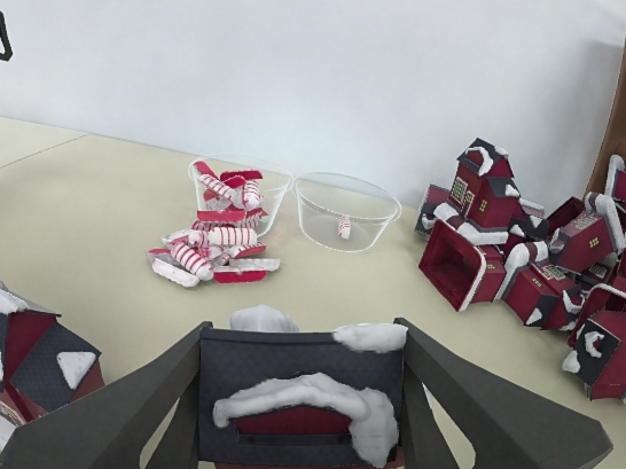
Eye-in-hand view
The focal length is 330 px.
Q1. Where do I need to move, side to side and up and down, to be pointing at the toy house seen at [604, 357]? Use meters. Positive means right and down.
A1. [0.287, 0.119]

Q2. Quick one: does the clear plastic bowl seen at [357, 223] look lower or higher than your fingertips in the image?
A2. Higher.

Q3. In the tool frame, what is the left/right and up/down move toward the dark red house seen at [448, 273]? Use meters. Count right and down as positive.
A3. [0.193, 0.144]

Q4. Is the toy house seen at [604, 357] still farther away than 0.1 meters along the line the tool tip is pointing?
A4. No.

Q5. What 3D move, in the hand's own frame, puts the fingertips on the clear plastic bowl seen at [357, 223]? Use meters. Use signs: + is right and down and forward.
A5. [0.066, 0.074, 0.244]

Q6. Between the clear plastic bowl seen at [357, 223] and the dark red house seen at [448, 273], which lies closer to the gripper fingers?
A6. clear plastic bowl

